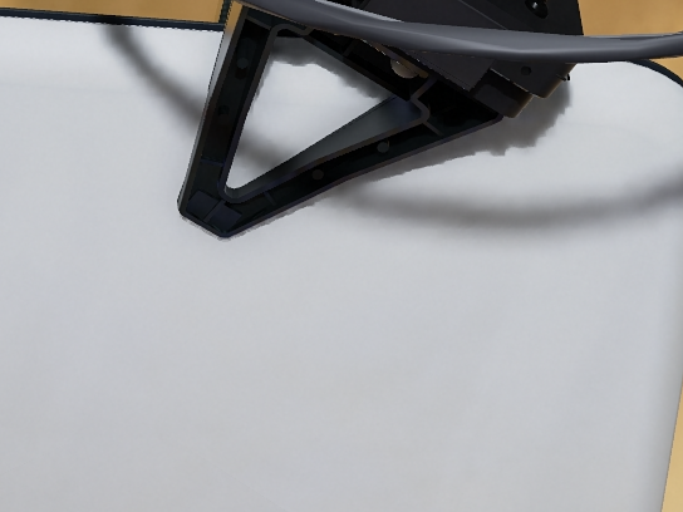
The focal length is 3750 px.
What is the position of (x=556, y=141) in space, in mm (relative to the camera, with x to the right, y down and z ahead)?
(49, -26, 863)

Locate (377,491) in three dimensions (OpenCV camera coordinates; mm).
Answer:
(9, 58, 921)

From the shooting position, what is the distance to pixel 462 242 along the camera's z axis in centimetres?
87.9

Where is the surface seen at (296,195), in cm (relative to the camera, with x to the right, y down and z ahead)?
(-1.0, -1.4, 86.7)

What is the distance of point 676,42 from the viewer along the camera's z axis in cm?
71.8

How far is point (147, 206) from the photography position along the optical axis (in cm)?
87.3

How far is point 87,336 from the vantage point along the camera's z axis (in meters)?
0.894

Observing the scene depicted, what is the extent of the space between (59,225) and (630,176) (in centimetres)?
13.3

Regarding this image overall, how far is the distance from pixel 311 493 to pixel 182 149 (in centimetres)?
10.5

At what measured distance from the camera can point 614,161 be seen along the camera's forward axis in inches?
34.10

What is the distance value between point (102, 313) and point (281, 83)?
7.6cm

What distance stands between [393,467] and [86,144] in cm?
11.8

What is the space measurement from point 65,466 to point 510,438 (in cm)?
10.9

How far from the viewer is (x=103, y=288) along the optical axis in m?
0.886

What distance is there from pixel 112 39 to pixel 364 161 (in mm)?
64

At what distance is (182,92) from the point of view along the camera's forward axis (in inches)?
33.67

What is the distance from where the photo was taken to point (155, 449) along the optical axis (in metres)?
0.913

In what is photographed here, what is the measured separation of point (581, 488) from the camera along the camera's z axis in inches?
36.25
